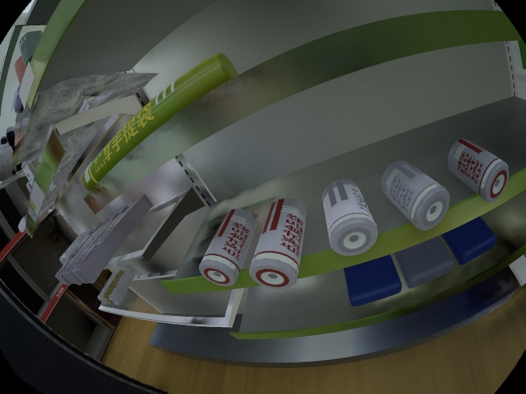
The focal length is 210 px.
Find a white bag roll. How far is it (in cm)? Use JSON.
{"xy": [270, 253], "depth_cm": 20.0}
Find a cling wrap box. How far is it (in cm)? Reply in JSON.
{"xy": [97, 256], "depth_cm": 35.9}
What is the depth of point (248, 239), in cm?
28.9
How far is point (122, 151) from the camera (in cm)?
20.0
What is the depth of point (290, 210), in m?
0.252
